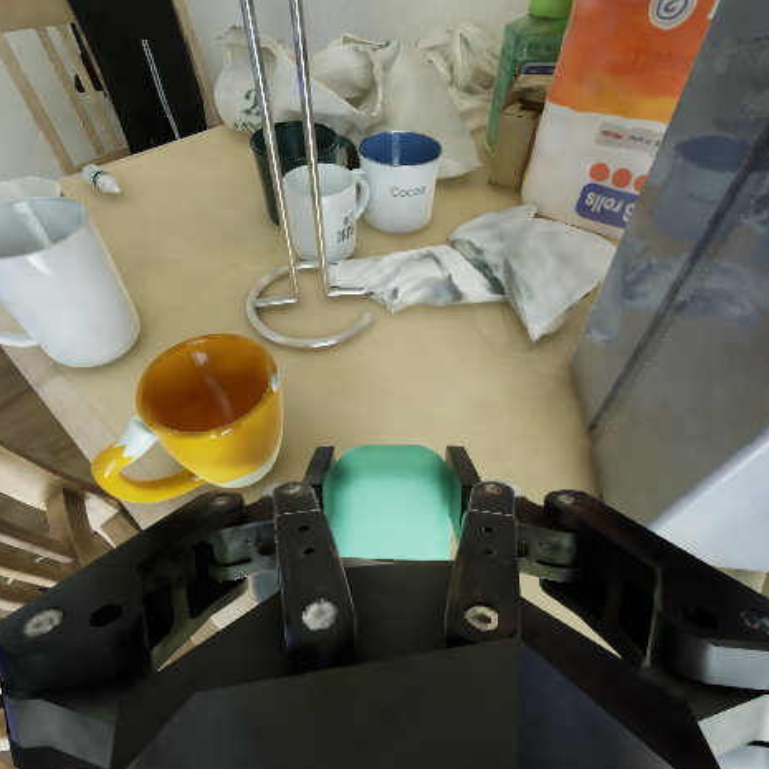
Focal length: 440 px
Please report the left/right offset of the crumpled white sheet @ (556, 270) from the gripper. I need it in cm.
16.5 cm to the right
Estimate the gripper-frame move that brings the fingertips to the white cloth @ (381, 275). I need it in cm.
0.3 cm to the left; 8.3 cm up; 32.0 cm forward
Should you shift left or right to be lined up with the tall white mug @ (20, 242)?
left
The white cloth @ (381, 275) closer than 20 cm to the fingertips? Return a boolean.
false
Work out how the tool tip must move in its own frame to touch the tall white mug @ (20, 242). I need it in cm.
30.6 cm to the left; 10.7 cm up; 22.7 cm forward
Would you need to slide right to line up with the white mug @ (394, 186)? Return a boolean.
true
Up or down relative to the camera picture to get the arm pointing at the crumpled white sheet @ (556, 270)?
up
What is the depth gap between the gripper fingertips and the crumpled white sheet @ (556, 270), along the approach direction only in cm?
27.6 cm
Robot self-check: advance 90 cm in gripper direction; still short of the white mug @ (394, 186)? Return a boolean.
false
